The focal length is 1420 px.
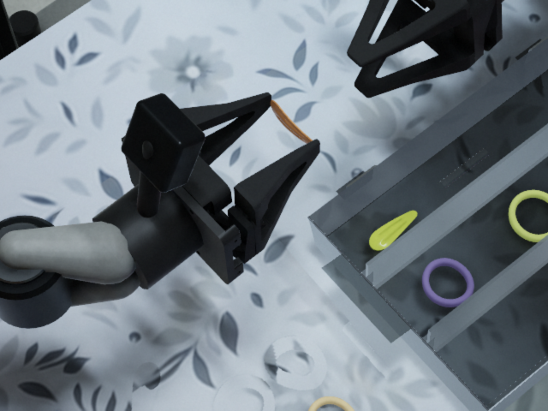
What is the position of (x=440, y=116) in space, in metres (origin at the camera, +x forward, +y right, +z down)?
(1.144, 0.134, -0.072)

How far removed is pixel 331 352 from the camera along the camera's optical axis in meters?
1.054

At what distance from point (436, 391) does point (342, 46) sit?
1.008ft

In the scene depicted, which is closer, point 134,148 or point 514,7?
point 134,148

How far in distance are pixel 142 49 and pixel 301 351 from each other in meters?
0.299

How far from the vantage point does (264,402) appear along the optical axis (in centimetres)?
103.8

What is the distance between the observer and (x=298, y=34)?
46.58 inches

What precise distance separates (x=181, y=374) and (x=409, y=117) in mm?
280

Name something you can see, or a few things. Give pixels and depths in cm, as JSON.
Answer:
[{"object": "light orange hair tie", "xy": [339, 401], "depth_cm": 102.9}, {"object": "purple ring", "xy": [468, 275], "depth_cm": 106.5}, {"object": "yellow-green hair clip", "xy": [383, 235], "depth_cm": 108.6}, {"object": "yellow ring", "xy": [531, 235], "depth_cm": 107.9}, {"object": "grey divider", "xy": [515, 166], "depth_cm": 108.5}, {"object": "orange hair clip", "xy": [300, 134], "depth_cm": 93.7}]

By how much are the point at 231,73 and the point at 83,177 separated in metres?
0.151

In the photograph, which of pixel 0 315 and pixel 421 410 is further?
pixel 421 410

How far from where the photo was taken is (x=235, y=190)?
879 millimetres

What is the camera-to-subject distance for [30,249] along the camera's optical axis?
2.802ft

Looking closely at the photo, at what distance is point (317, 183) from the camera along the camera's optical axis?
3.671ft

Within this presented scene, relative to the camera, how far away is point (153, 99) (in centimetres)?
82.5

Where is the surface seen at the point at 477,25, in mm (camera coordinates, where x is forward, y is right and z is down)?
(940, 134, -119)

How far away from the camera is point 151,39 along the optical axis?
118.5 centimetres

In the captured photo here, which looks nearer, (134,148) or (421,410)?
(134,148)
